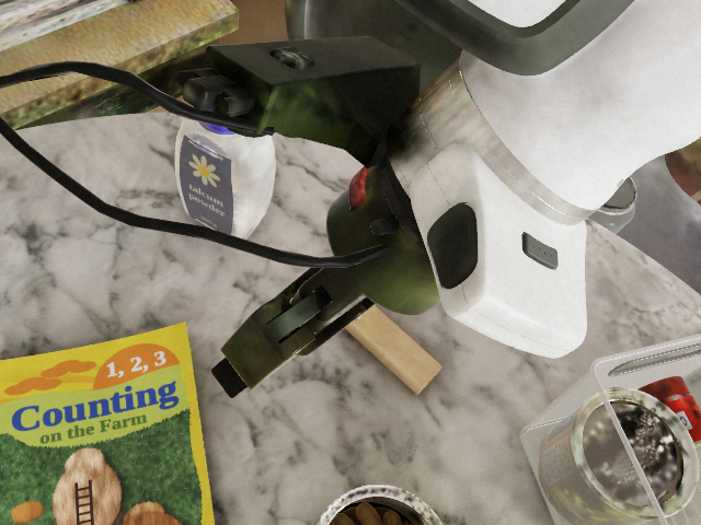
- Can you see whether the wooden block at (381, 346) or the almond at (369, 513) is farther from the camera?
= wooden block
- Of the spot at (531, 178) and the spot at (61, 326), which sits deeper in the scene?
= spot at (61, 326)
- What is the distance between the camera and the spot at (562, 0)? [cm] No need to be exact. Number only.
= 22
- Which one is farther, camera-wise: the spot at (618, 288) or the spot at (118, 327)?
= spot at (618, 288)
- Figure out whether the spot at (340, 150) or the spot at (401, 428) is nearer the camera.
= spot at (401, 428)
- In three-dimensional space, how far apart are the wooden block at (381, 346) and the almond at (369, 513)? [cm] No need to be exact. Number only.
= 12
